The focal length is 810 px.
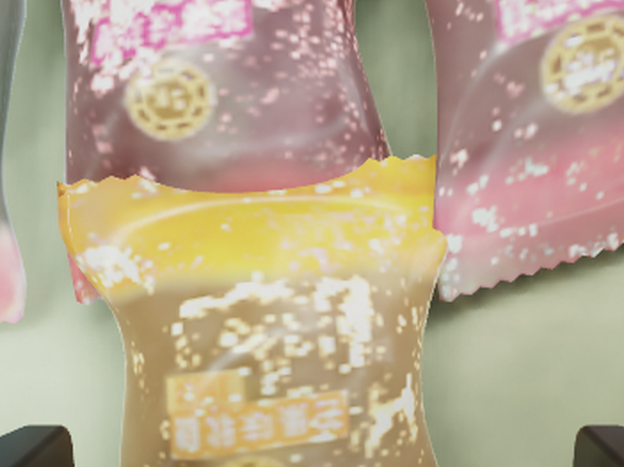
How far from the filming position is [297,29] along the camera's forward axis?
111 mm

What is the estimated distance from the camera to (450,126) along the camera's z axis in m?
0.116

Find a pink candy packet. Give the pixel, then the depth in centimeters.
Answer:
(596, 94), 11.2 centimeters

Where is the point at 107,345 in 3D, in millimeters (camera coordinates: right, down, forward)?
(-33, 18, 132)

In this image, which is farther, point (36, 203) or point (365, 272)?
point (36, 203)

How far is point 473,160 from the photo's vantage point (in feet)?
0.384

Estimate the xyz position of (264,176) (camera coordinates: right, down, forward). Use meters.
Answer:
(-0.007, -0.008, 0.116)

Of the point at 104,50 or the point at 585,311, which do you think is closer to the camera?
the point at 104,50

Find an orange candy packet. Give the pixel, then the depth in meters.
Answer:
(328, 311), 0.106 meters

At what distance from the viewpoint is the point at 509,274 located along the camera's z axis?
0.125 meters

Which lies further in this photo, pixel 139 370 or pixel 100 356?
pixel 100 356

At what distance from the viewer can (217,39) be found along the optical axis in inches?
4.29

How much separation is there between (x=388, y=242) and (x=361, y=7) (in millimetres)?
45

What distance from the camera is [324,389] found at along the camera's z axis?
0.104 m

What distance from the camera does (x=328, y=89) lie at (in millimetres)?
113

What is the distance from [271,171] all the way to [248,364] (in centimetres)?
2.8

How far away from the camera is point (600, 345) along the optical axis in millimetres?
135

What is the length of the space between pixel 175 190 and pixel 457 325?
0.170 ft

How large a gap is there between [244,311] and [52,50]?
0.200 feet
